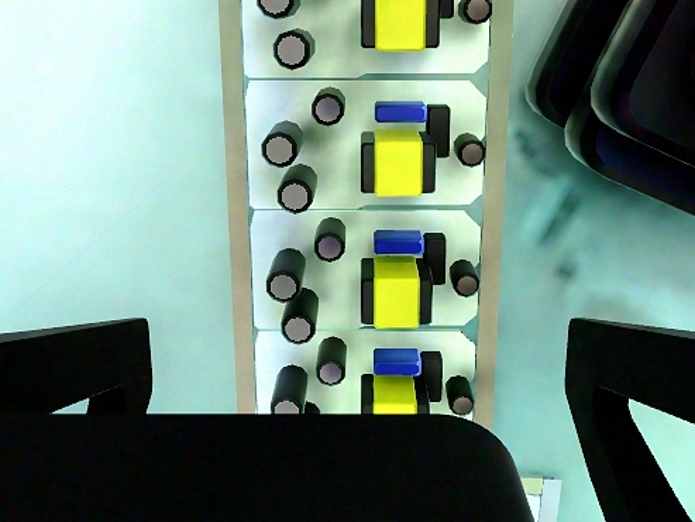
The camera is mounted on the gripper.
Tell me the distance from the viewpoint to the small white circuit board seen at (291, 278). ~0.154 metres.
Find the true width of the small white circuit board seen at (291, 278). ~0.027 metres.
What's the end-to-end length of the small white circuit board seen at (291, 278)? ~0.054 metres.
